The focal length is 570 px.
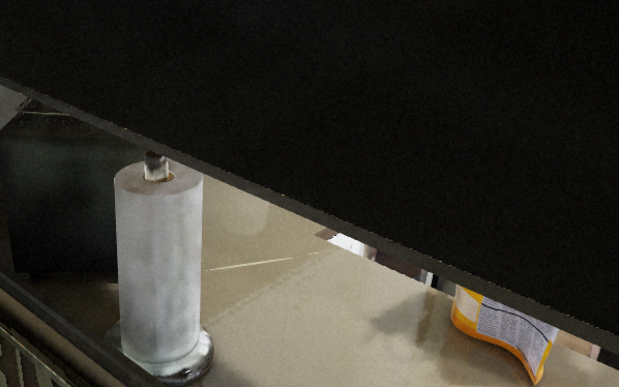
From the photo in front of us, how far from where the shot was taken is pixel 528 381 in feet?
3.122

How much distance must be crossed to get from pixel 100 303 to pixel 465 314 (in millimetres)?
657

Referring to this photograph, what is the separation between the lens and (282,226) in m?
1.378

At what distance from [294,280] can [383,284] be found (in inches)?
7.28

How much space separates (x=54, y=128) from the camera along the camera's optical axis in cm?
100.7

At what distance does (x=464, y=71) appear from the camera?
354 millimetres

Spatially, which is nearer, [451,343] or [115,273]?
[451,343]

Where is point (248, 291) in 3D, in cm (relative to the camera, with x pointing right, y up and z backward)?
(-11.8, -19.0, -111.6)

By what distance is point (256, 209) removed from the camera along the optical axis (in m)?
1.447

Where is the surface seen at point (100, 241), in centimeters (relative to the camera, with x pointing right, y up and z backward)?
(-38.2, -8.8, -105.5)

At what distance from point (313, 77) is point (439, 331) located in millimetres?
752

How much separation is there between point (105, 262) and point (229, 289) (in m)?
0.236

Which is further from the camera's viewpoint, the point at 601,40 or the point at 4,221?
the point at 4,221

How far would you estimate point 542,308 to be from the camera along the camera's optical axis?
14.26 inches

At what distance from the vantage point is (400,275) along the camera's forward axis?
4.003 ft

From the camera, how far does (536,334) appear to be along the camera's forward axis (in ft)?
3.060

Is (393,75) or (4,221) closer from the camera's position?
(393,75)
